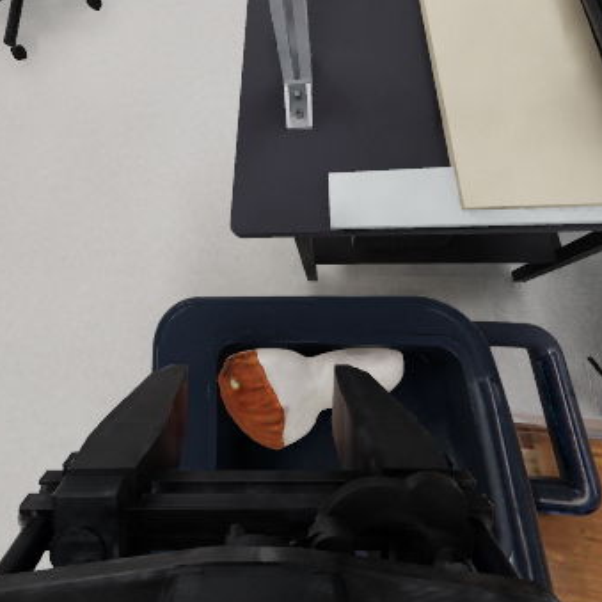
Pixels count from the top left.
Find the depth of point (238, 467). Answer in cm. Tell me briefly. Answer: 20.1 centimetres, roughly.
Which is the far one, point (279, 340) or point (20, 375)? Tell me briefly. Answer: Point (20, 375).
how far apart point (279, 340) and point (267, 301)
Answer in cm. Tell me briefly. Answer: About 2.0 centimetres.
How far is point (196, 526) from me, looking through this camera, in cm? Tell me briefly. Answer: Maybe 9.1 centimetres.
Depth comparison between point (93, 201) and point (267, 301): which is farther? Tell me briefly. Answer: Point (93, 201) is more distant.
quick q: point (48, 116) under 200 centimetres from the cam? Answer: Yes
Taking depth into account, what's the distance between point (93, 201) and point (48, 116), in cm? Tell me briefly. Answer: Around 44.3 centimetres, point to point.
